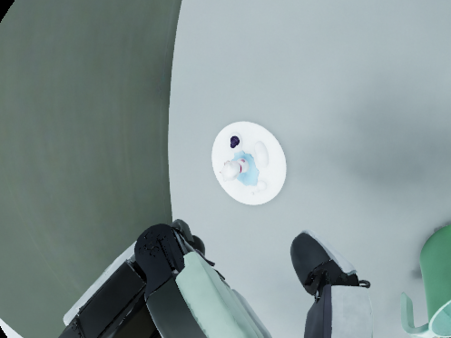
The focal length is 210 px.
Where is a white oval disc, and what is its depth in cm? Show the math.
Pixel: (247, 177)
Opposite edges: (249, 121), (249, 204)
Span in the image = 204 - 121 = 83 px
Real span: about 10.8 cm
Depth = focal length * real span / span in the image = 210 * 10.8 / 83 = 27.3 cm
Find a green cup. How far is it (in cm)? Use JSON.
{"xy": [449, 270], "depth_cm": 11.2}
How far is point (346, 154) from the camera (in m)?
0.200
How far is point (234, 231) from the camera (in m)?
0.307
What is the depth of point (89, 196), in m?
0.360
